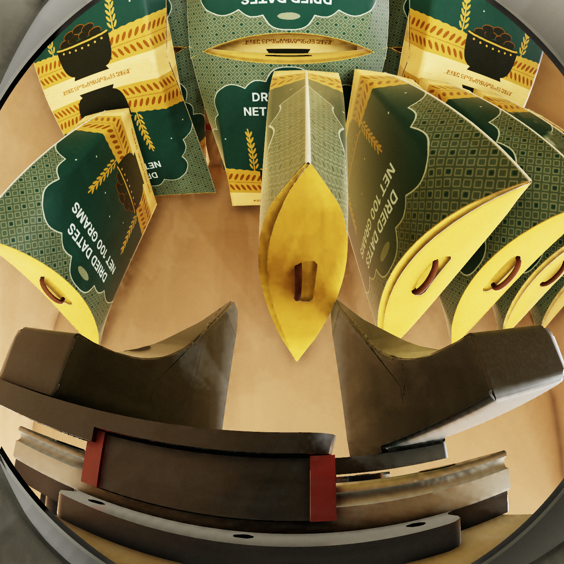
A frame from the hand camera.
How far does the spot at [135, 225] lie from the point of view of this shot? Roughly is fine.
around 21 cm
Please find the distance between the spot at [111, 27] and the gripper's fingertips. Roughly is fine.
around 21 cm
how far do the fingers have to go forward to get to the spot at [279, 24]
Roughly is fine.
around 12 cm
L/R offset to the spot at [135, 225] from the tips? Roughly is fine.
left 12 cm
